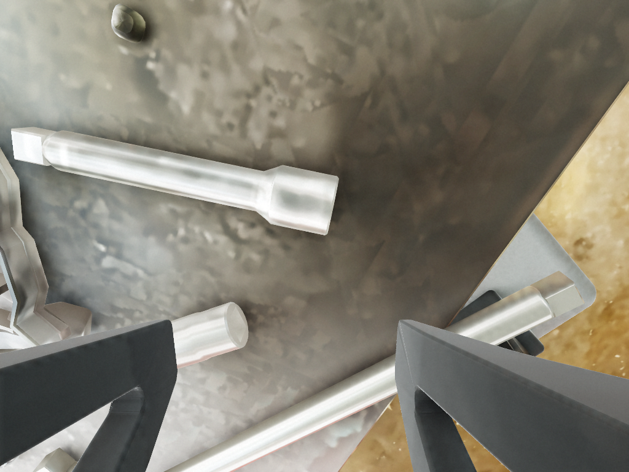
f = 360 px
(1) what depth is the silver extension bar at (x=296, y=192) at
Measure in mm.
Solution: 133 mm
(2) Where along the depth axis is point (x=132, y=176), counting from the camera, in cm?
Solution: 14.0 cm
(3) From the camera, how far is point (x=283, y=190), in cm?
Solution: 13.4 cm
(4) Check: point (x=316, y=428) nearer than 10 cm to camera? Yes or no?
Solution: no
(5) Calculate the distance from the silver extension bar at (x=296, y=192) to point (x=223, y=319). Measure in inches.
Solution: 2.7 in
